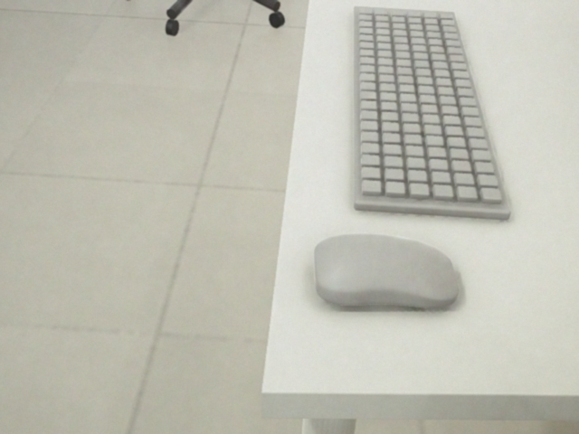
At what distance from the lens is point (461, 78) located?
753mm

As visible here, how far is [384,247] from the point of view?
0.506 m

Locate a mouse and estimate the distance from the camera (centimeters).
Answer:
[367,264], 49.5 centimeters

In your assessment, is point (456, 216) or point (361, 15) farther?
point (361, 15)

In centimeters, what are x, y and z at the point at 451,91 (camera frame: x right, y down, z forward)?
(15.8, -12.2, 72.6)

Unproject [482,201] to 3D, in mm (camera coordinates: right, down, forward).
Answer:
(152, -12, 589)

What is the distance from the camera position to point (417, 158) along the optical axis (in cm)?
62.8

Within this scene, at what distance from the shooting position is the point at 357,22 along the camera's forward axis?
869 mm

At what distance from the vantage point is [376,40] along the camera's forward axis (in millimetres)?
820

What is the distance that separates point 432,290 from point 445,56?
0.385 metres

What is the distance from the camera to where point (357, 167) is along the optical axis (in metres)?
0.625

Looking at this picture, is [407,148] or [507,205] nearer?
[507,205]

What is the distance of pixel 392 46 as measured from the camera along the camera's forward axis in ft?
2.686

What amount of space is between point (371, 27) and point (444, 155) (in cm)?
27.1

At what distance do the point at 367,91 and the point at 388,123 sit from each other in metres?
0.061

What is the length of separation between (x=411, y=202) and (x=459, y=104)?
0.176 m

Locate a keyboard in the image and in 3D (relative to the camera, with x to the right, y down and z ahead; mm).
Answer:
(441,142), at (132, -65, 651)

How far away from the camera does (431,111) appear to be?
694mm

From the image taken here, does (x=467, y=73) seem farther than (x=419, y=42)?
No
